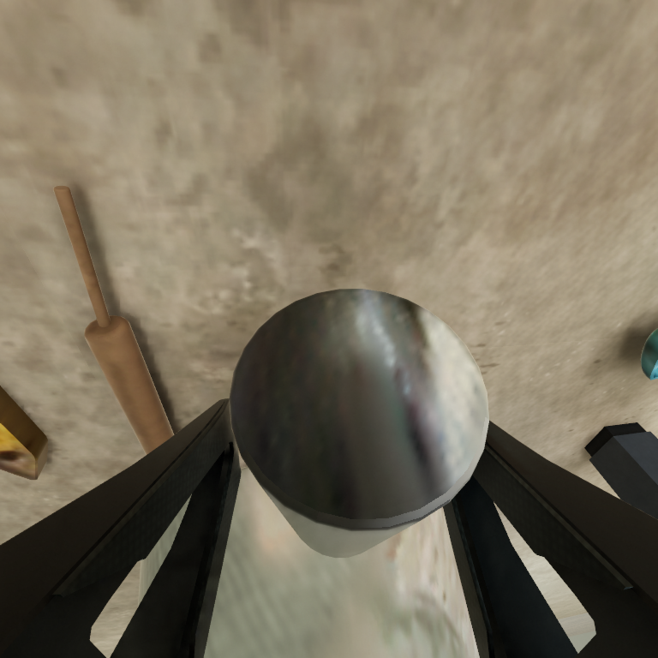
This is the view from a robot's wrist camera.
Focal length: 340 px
The lateral move that lines the hand up with the brown screwdriver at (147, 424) is 104 millimeters left.
Along the tool axis, the brown screwdriver sits beyond the tool tip by 67 millimeters.
